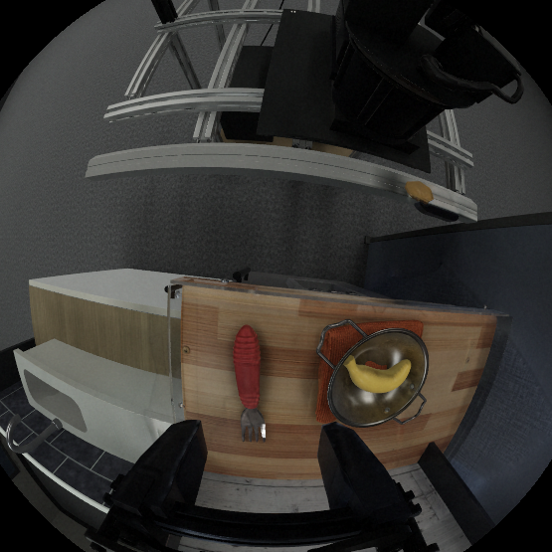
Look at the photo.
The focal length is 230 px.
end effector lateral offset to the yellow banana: 105 mm right.
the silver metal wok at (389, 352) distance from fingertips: 155 mm.
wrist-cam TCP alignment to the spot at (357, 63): 63 mm right, then 217 mm up.
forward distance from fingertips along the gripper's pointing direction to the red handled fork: 99 mm.
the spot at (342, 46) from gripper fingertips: 278 mm.
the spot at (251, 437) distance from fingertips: 158 mm.
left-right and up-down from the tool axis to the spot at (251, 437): 20 mm left, then 111 mm down.
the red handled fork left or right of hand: Left.
